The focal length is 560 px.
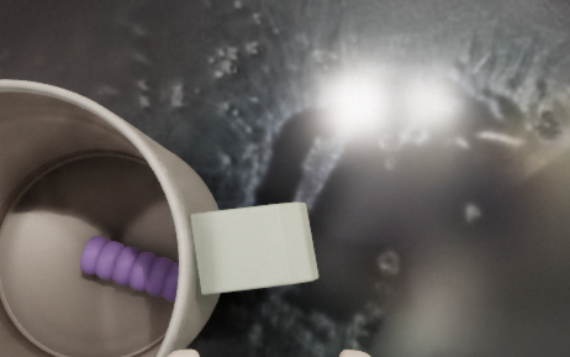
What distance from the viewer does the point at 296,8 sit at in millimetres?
234

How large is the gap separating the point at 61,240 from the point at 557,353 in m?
0.195

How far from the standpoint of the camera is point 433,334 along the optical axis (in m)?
0.222

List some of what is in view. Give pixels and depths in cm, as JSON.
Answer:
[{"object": "purple pen grip", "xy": [131, 258], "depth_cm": 19.2}]

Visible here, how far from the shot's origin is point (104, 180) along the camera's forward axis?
208 mm

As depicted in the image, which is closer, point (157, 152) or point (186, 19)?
point (157, 152)

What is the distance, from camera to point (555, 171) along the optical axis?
0.233m

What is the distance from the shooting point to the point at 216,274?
0.134 metres

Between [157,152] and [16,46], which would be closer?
[157,152]

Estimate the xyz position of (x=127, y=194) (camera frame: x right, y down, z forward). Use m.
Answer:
(-0.059, 0.006, 0.208)

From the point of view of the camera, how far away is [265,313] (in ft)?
0.719

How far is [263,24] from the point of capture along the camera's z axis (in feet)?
0.764

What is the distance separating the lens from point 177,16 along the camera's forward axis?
23.1 centimetres

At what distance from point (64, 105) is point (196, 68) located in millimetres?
97

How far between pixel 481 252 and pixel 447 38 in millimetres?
90

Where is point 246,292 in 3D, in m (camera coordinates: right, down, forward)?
(-0.015, 0.044, 0.220)

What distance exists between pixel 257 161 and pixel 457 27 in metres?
0.103
